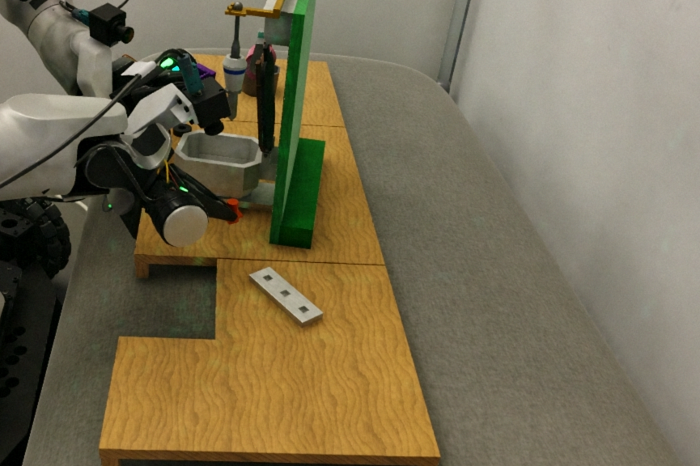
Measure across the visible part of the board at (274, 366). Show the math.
Real span: about 24.6 cm
Edge pixels: (112, 370), (414, 364)
Apparent span = sqrt((414 - 112)^2 + (370 - 364)^2) = 302 px
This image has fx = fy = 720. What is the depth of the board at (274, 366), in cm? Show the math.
Depth = focal length * real span / apparent span = 720 * 24.6 / 302 = 58.6 cm
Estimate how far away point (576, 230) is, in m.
1.009
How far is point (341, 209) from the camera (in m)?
0.788
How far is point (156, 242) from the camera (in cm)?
71.3
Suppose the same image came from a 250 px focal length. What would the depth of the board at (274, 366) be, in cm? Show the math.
Depth = focal length * real span / apparent span = 250 * 24.6 / 302 = 20.4 cm
